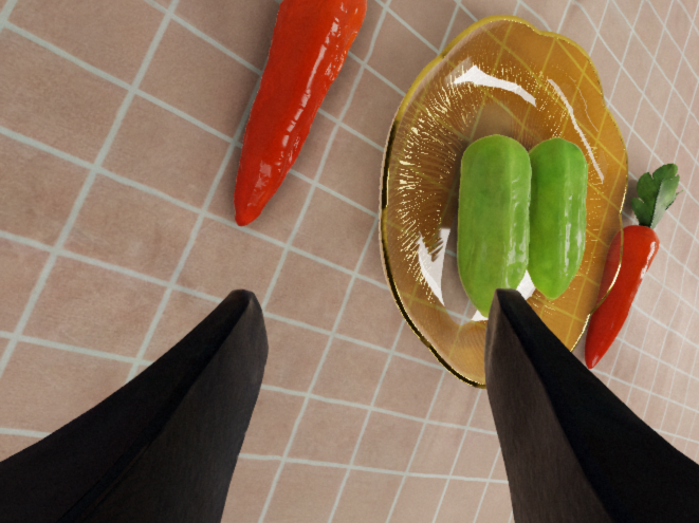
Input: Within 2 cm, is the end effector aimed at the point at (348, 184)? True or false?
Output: false
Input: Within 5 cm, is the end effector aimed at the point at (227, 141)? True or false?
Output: false
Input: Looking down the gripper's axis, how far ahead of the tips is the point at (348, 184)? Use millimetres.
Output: 159 mm
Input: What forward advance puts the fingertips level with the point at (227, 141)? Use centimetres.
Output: 13.3 cm
